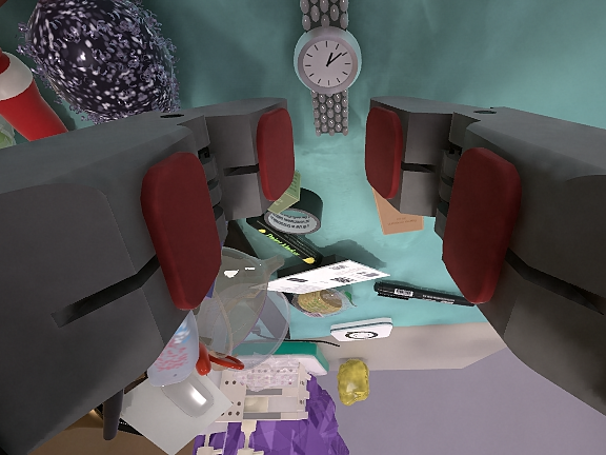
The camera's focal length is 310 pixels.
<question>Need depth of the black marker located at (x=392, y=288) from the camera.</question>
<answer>Roughly 32.7 centimetres.</answer>
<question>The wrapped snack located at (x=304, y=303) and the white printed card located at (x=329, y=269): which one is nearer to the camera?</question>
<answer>That would be the white printed card.</answer>
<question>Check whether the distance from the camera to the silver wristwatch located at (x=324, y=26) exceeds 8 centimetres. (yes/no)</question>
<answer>yes</answer>
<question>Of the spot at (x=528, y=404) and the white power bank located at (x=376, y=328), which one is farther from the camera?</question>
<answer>The spot at (x=528, y=404), it's more distant.</answer>
